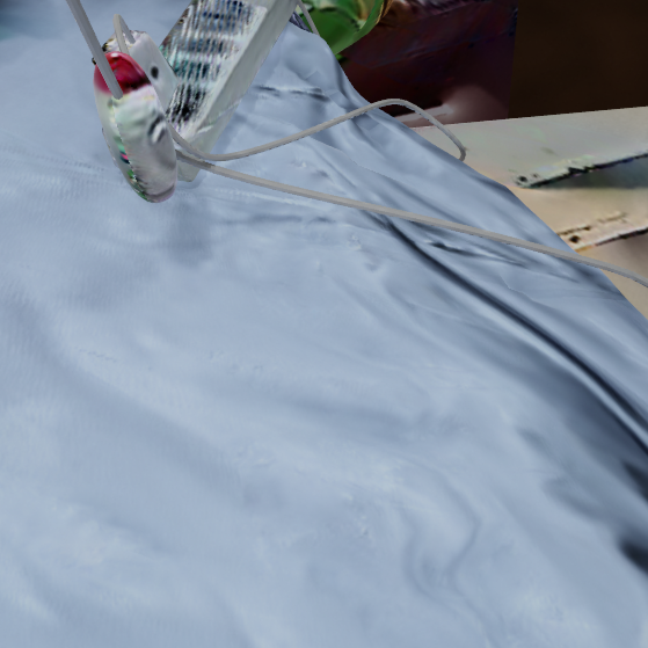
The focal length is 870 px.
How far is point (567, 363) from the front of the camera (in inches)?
16.80

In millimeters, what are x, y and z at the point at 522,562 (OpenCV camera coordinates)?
(77, 92, 338)

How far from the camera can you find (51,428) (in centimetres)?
40.3

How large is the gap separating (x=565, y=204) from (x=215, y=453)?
0.56m

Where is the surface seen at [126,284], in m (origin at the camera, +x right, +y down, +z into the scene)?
(-0.103, -0.021, 0.453)

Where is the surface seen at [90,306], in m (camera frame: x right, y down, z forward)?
(-0.120, -0.009, 0.446)

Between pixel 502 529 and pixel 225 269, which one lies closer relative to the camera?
pixel 502 529

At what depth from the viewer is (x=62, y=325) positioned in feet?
1.45

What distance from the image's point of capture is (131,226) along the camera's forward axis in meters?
0.48

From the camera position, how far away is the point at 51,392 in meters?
0.42

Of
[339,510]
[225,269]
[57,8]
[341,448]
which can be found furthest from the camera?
[57,8]

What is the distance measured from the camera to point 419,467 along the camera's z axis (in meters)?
0.36

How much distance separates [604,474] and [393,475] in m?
0.09

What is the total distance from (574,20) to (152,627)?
4.333ft

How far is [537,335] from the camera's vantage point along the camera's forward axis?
0.44 metres

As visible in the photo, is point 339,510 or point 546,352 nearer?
point 339,510

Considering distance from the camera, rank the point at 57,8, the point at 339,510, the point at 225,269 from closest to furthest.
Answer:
the point at 339,510 → the point at 225,269 → the point at 57,8

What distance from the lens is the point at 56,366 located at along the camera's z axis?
42.5 cm

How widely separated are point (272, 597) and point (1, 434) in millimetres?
155

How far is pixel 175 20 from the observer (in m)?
0.60

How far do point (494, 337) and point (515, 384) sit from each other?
0.03 metres

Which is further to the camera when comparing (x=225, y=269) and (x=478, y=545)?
(x=225, y=269)

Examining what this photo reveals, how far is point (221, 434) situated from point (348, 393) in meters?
0.06
